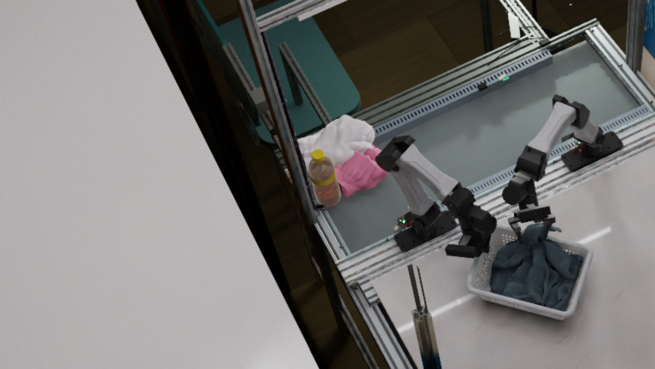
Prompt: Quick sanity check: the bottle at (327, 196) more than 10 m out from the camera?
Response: no

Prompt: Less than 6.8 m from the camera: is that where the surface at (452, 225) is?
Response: yes

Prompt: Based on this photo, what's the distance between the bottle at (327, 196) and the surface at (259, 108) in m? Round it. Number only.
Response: 0.4

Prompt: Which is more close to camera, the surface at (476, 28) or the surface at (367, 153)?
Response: surface at (367, 153)

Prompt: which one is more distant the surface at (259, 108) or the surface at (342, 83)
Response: surface at (342, 83)

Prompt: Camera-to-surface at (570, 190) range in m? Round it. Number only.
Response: 4.2

